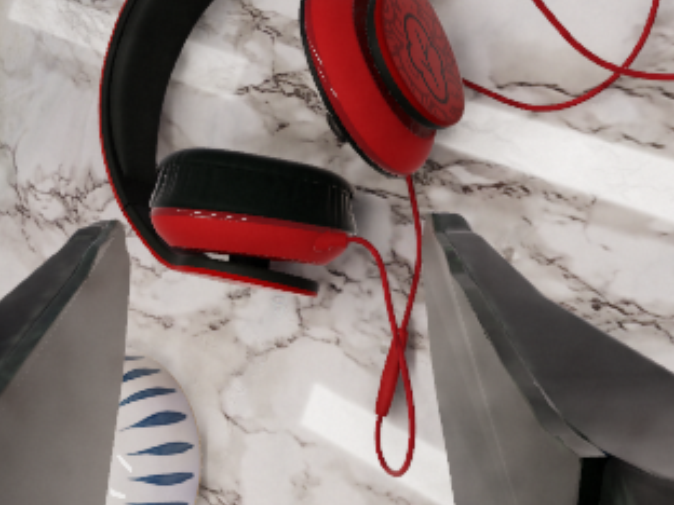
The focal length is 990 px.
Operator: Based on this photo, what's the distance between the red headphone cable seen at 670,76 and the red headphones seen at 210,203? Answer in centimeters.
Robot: roughly 17.8cm
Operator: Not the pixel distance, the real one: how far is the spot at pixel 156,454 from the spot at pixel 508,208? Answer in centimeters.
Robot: Somewhere around 19.9cm.
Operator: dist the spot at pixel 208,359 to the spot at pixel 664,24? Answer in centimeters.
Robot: The distance is about 26.0cm.
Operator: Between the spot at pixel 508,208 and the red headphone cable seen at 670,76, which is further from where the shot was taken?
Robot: The spot at pixel 508,208 is the farther one.
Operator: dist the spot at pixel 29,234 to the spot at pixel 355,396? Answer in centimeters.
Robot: Looks like 23.5cm.
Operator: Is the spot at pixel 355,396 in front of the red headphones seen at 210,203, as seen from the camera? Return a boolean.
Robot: false
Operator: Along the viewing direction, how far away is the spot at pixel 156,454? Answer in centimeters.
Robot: Maybe 46.5cm.
